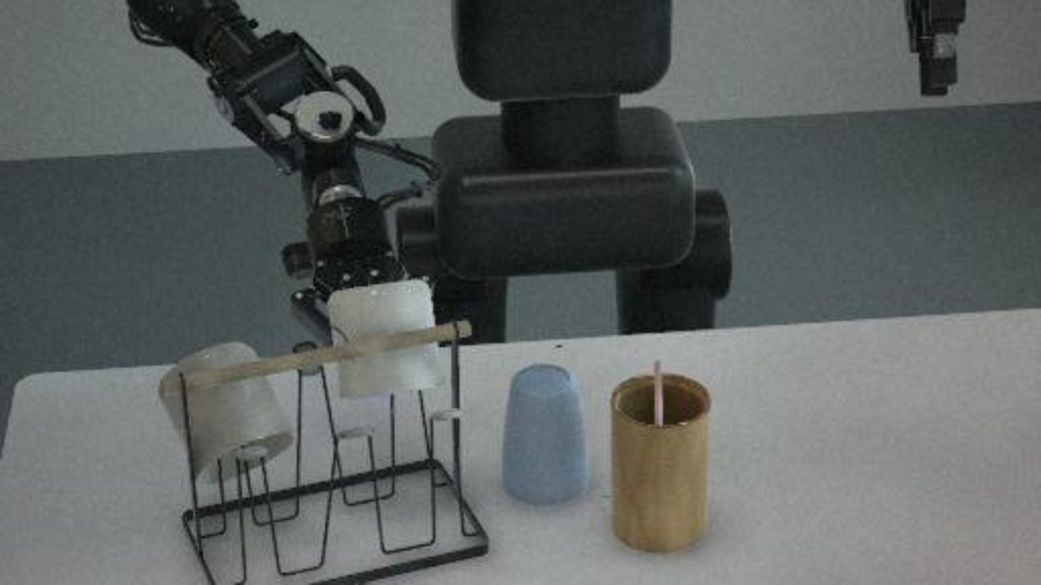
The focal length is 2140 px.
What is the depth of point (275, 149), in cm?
200.5
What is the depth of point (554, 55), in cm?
209.4
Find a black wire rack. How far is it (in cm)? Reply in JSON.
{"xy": [305, 354], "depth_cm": 173.4}
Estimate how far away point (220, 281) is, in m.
3.668
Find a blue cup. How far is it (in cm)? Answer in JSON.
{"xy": [547, 413], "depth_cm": 182.0}
